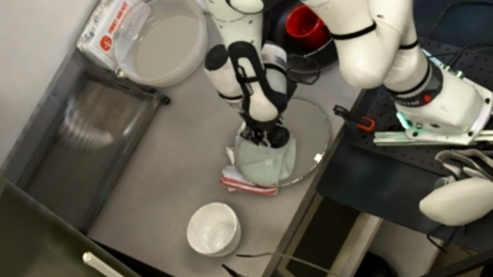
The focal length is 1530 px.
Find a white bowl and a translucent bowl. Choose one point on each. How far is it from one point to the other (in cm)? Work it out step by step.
White bowl: pixel (217, 218), depth ≈ 368.6 cm
Translucent bowl: pixel (165, 20), depth ≈ 403.3 cm
Gap in the image plane ≈ 52.4 cm
Depth gap = 403.3 - 368.6 = 34.7 cm
Distance = √(gap in the image plane² + depth gap²) = √(52.4² + 34.7²) = 62.8 cm
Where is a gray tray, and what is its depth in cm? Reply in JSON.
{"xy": [86, 172], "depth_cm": 396.2}
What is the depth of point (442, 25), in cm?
361.2
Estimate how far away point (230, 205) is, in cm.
372.0
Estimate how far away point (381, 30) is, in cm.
316.3
